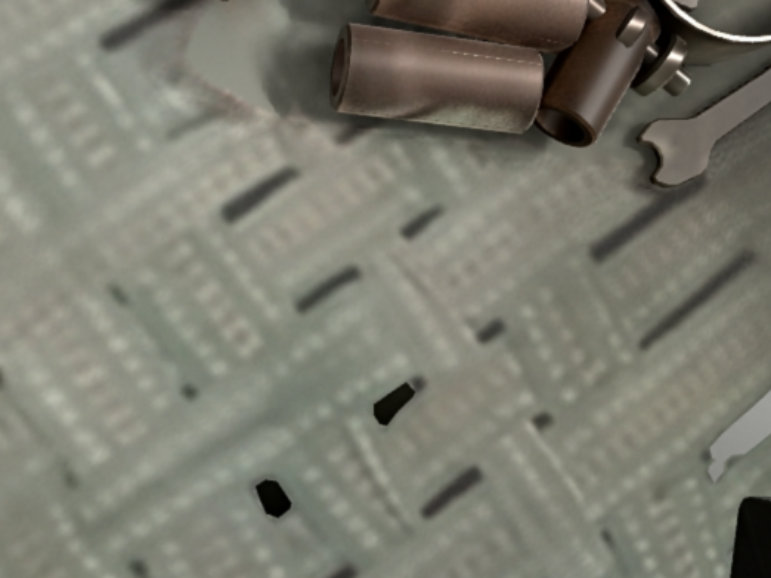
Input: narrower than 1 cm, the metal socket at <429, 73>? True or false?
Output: false
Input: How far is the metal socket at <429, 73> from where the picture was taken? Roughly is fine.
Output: around 38 cm
